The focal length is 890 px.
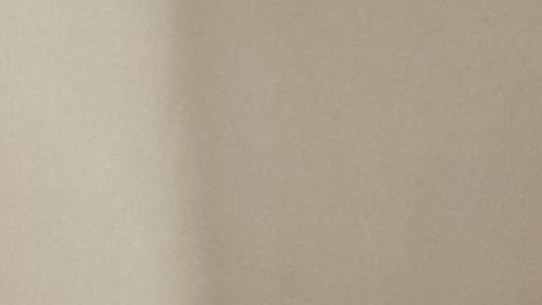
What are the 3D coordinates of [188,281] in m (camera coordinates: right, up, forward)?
(-0.003, -0.004, 0.031)

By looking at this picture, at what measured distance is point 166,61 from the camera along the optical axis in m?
0.029

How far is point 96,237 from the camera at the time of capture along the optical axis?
0.107 feet

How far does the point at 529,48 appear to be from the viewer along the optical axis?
1.02 inches

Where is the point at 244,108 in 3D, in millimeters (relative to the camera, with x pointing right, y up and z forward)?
(-1, 1, 29)

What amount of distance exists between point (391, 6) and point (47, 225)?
0.016 metres

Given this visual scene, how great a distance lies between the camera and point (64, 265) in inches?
1.33

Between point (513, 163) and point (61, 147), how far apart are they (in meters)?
0.016

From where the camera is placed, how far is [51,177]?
0.033 meters

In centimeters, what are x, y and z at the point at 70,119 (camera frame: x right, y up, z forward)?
(-0.7, 0.1, 3.2)

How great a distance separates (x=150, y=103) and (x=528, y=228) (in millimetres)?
13

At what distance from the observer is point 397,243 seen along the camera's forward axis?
28mm

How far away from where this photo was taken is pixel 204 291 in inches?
1.22

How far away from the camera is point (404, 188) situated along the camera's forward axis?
0.028 meters

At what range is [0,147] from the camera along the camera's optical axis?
0.034m
